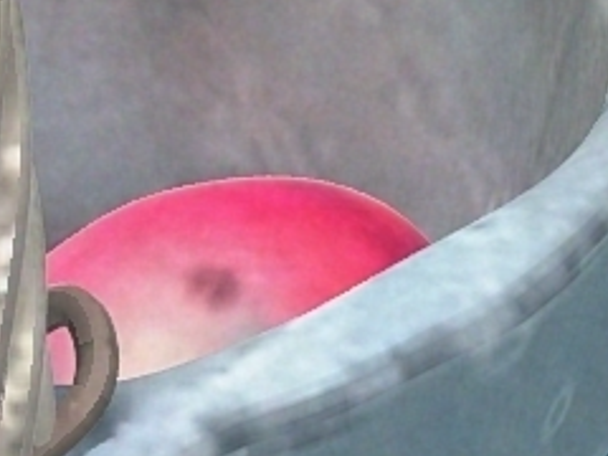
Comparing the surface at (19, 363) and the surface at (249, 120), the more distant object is the surface at (249, 120).
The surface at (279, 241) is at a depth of 644 millimetres.
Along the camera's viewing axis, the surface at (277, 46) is 708 millimetres out.
